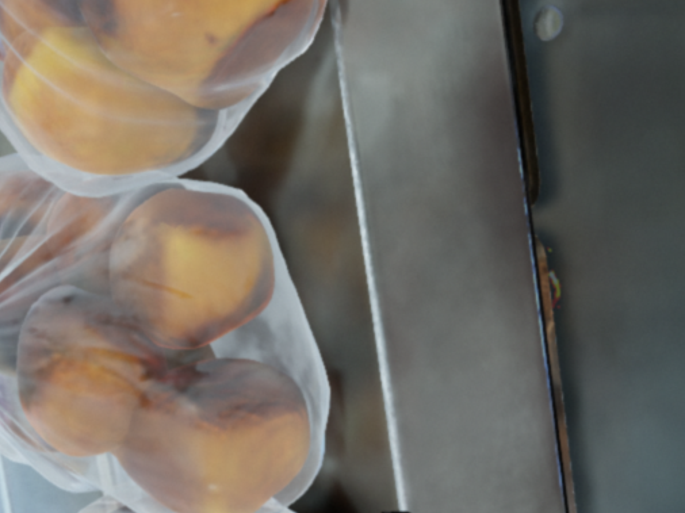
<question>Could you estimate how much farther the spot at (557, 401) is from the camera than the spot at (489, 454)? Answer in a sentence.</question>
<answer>From the camera, the spot at (557, 401) is more distant than the spot at (489, 454) by 507 mm.</answer>
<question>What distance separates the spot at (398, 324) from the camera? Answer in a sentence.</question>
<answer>Seen from the camera, the spot at (398, 324) lies at a depth of 230 mm.</answer>
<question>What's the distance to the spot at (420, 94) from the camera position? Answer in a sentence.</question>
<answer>The camera sees the spot at (420, 94) at a depth of 232 mm.</answer>
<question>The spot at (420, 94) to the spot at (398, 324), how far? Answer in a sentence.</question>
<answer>The real-world distance between the spot at (420, 94) and the spot at (398, 324) is approximately 70 mm.</answer>
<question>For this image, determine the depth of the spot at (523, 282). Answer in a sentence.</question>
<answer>The spot at (523, 282) lies at roughly 246 mm from the camera.</answer>
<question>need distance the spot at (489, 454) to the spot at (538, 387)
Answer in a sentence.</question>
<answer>The actual distance between the spot at (489, 454) and the spot at (538, 387) is close to 27 mm.</answer>
